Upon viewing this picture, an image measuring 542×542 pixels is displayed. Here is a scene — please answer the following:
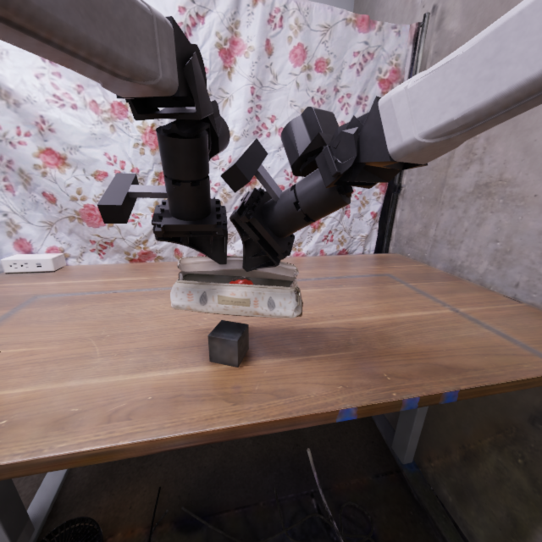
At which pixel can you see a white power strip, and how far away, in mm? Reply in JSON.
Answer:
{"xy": [22, 263], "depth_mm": 798}

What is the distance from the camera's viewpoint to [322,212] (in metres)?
0.315

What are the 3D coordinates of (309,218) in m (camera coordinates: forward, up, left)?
(0.331, 0.068, -0.050)

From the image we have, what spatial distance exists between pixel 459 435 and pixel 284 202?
1085mm

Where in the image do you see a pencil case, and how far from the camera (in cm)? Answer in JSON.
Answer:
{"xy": [201, 273], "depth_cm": 46.3}

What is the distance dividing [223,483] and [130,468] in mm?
404

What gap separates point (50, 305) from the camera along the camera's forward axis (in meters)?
0.610

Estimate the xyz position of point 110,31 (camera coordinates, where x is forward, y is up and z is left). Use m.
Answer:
(0.166, 0.157, 0.105)

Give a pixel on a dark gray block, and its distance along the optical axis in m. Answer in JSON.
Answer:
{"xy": [224, 337], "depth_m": 0.408}

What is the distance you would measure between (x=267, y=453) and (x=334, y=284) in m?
0.894

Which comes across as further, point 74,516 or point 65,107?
point 74,516

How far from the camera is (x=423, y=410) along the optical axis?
989mm

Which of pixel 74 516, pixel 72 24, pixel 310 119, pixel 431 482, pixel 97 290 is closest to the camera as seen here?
pixel 72 24

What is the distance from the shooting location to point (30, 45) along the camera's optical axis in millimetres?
144

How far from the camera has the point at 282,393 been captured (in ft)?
1.213

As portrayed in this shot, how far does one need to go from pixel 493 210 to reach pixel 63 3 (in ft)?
3.243

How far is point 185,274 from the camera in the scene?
46.1 cm

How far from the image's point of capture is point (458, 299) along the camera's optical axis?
694mm

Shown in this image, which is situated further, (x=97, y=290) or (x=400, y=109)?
(x=97, y=290)

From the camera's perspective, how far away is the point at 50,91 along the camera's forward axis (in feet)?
2.266
